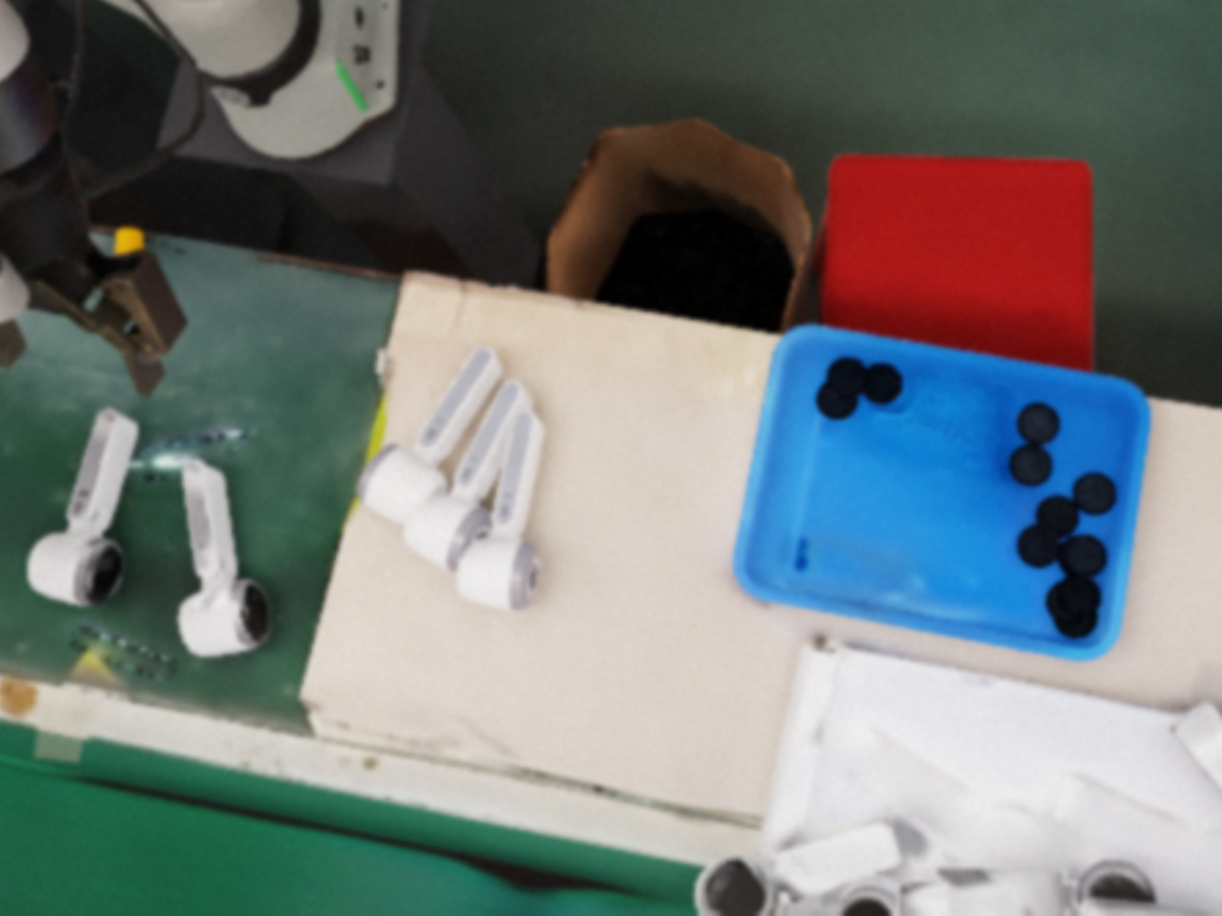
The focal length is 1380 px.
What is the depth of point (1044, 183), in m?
1.550
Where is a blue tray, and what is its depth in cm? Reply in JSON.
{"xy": [936, 464], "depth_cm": 119.8}
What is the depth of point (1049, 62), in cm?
207.5
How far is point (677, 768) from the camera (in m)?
1.164
